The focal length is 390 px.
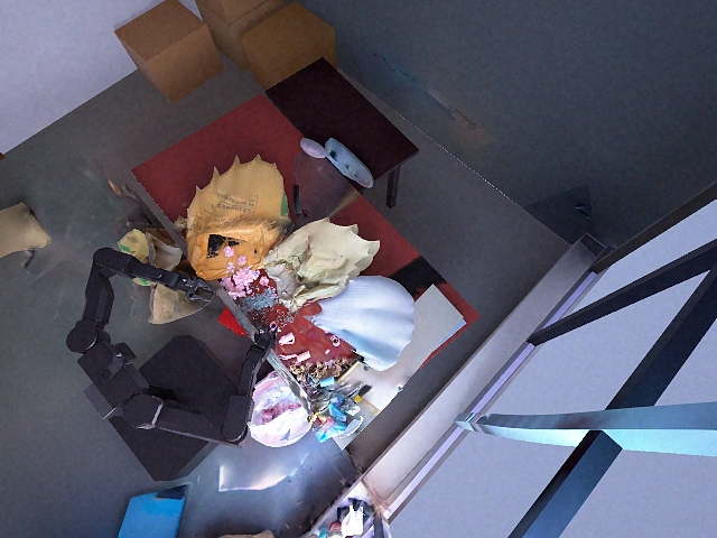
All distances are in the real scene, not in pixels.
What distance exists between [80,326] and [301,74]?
186.9 cm

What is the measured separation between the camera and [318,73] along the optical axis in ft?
8.14

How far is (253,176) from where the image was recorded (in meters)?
2.07

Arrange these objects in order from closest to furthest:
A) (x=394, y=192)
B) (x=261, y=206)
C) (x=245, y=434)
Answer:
(x=245, y=434)
(x=261, y=206)
(x=394, y=192)

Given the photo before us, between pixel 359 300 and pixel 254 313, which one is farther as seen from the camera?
pixel 254 313

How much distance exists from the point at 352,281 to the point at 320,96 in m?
1.34

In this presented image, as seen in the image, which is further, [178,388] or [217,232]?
[178,388]

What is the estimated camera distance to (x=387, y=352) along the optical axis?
5.325 ft

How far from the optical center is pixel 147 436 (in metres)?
2.15

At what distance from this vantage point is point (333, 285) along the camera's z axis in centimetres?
184.8

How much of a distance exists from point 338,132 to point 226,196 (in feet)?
2.52

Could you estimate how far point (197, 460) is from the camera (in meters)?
2.19

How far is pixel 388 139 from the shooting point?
228.8cm

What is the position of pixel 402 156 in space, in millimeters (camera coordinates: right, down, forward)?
(252, -641, 2244)

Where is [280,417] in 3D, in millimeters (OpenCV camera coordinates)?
(-396, 756, 2008)

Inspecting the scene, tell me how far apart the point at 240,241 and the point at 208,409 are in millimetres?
957

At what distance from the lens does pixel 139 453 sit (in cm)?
211.7
